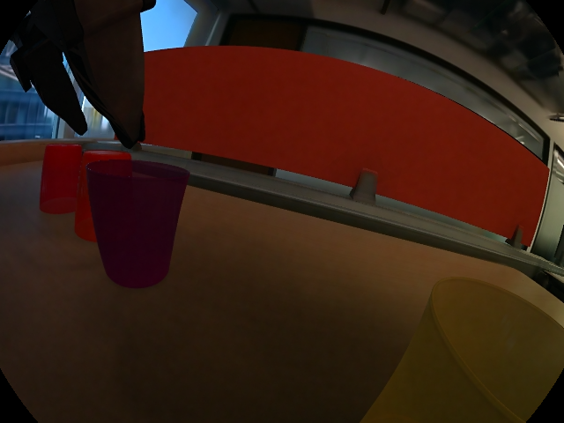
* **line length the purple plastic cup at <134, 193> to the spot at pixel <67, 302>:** 3.6 in
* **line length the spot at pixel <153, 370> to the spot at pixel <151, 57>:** 30.4 in
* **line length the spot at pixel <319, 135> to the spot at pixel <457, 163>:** 15.0 in
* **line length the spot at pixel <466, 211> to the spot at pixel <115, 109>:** 27.9 in
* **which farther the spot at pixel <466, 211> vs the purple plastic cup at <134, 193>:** the spot at pixel <466, 211>
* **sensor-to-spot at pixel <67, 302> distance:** 3.4 in
